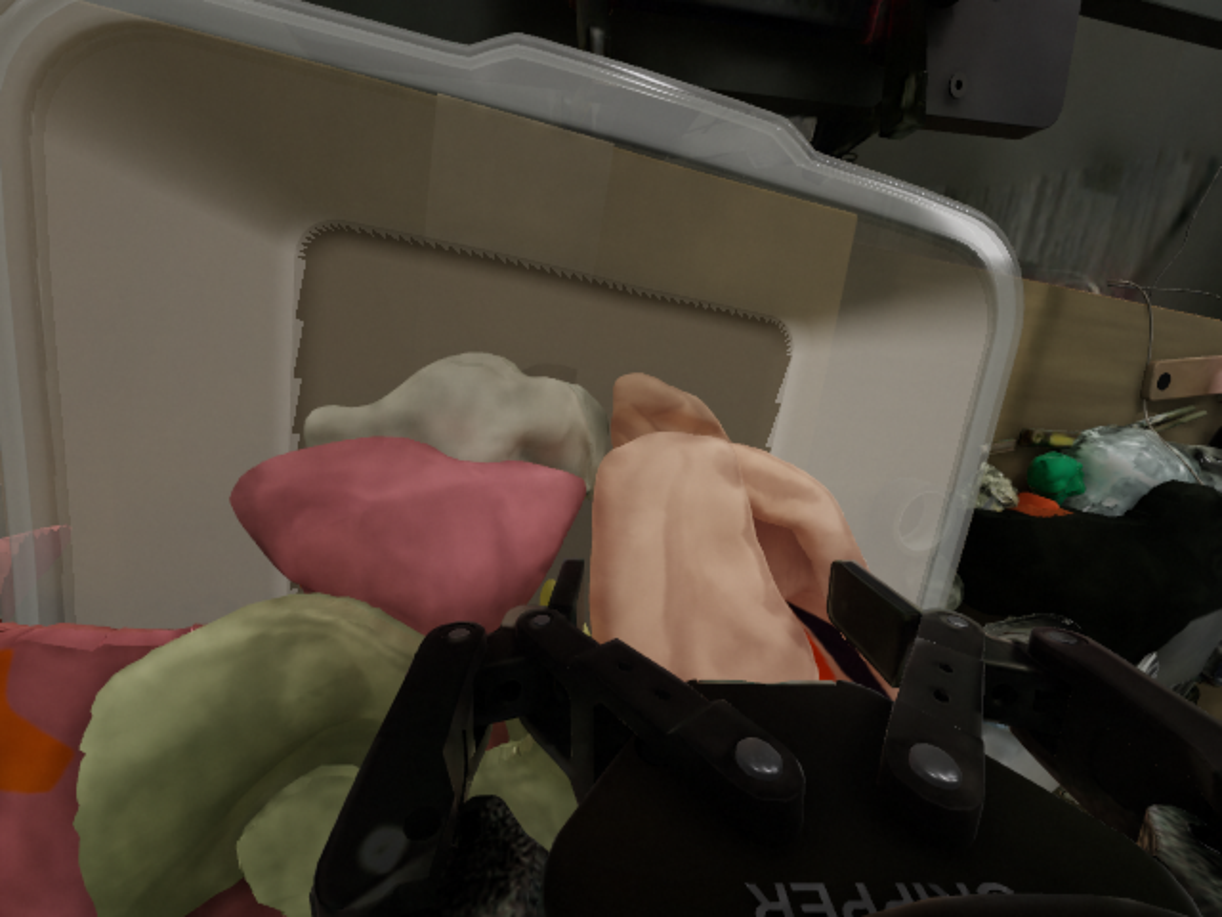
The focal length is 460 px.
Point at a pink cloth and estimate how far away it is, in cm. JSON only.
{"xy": [510, 520], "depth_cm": 15.0}
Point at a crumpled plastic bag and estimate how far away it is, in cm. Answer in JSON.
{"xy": [1116, 449], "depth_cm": 59.3}
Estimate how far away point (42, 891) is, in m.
0.105
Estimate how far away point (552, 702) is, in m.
0.108
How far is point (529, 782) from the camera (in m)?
0.131
